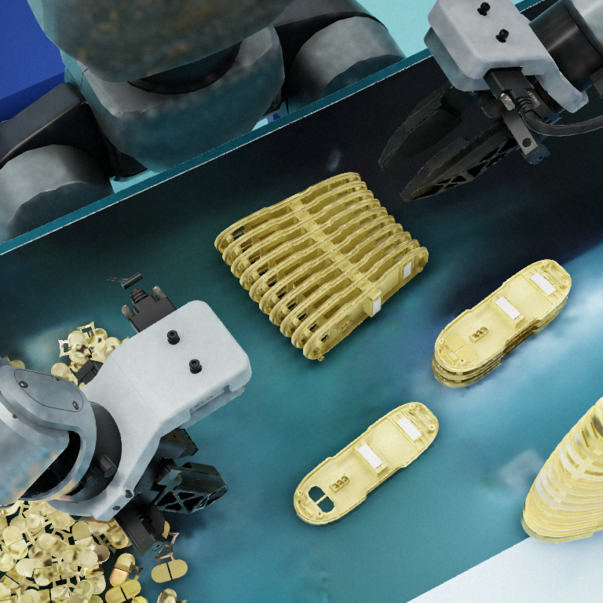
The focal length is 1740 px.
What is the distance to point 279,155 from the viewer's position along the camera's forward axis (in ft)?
3.620

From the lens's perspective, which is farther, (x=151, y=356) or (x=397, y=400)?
(x=397, y=400)

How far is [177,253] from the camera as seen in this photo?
1.071 metres

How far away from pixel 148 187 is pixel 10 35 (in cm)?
48.2

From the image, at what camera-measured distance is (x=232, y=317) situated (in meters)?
1.050

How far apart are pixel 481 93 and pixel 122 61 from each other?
211 millimetres

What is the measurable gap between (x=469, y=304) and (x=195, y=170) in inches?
7.61

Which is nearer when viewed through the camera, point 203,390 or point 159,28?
point 203,390

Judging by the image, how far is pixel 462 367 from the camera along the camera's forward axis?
3.296 feet

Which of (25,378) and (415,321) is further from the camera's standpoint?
(415,321)

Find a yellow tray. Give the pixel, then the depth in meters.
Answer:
(358,308), 1.036 meters

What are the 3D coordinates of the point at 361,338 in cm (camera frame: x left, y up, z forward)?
(-3.6, -2.2, 104.2)

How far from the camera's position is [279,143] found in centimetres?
110.8

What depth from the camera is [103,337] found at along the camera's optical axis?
40.96 inches

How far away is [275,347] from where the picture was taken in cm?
104.0

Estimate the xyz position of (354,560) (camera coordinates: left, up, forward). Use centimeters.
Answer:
(-3.0, -14.5, 97.7)

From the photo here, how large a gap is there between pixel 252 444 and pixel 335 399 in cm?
5.6

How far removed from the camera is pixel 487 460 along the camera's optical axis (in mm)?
1004
